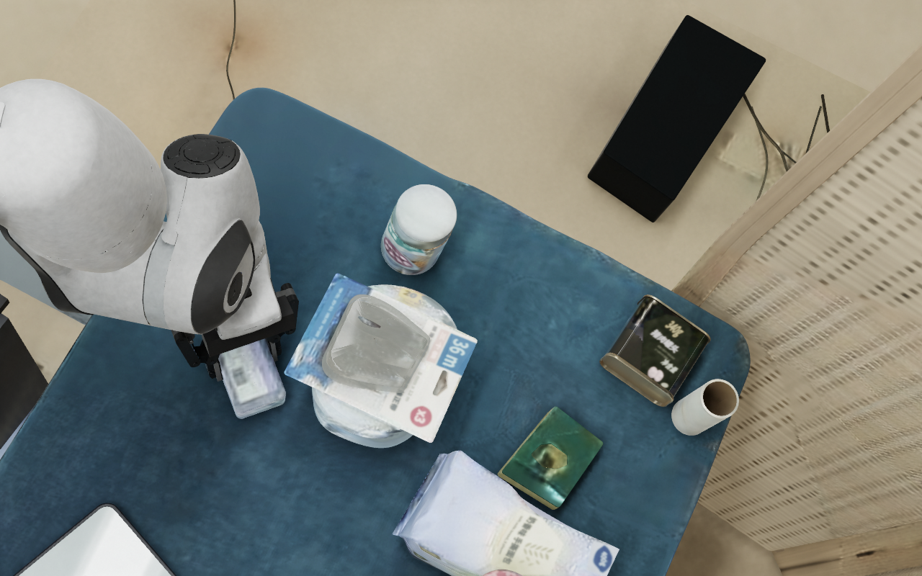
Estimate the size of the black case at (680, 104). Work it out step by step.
Real span: about 37.5 cm
Edge pixels: (619, 199), (726, 36)
Apparent span = sqrt((726 - 619)^2 + (199 - 36)^2) = 195 px
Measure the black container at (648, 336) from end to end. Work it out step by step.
Real span: about 10.4 cm
Edge pixels: (631, 387), (679, 314)
Apparent span = sqrt((679 - 631)^2 + (387 - 314)^2) = 87 px
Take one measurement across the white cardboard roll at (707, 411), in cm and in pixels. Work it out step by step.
Real span: about 4.4 cm
Edge pixels: (694, 391), (715, 424)
Apparent span = sqrt((715 - 694)^2 + (424 - 391)^2) = 39 px
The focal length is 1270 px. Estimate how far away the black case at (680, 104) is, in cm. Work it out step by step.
Distance from the camera = focal length * real span / apparent span = 1270 * 37.5 / 195 = 244.2 cm
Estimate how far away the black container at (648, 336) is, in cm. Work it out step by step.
Distance from the camera = focal length * real span / apparent span = 1270 * 10.4 / 87 = 151.8 cm
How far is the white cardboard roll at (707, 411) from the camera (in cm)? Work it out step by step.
Distance from the camera = focal length * real span / apparent span = 1270 * 4.4 / 39 = 143.3 cm
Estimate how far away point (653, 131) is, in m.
2.328
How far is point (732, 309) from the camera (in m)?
1.549
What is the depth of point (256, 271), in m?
1.250
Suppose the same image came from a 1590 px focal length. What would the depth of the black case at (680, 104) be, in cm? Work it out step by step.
Distance from the camera = focal length * real span / apparent span = 1590 * 37.5 / 195 = 305.8 cm
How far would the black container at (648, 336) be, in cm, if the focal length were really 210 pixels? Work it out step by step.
Distance from the camera = focal length * real span / apparent span = 210 * 10.4 / 87 = 25.1 cm
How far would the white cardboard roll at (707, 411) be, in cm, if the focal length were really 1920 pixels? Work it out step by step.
Distance from the camera = focal length * real span / apparent span = 1920 * 4.4 / 39 = 216.6 cm
